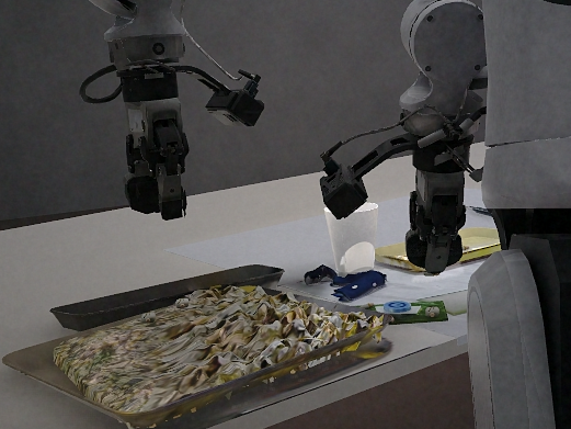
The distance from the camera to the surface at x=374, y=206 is one thousand one hundred forty-two millimetres.
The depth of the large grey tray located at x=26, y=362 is eight hundred sixty-three millimetres.
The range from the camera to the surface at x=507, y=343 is five hundred twenty-three millimetres.
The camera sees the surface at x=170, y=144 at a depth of nine hundred three millimetres.
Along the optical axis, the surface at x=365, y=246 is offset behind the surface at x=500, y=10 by five hundred sixty-seven millimetres.
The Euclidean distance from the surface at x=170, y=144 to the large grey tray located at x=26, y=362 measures two hundred fifty-four millimetres.
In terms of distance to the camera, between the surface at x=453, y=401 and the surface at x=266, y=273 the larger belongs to the surface at x=453, y=401.
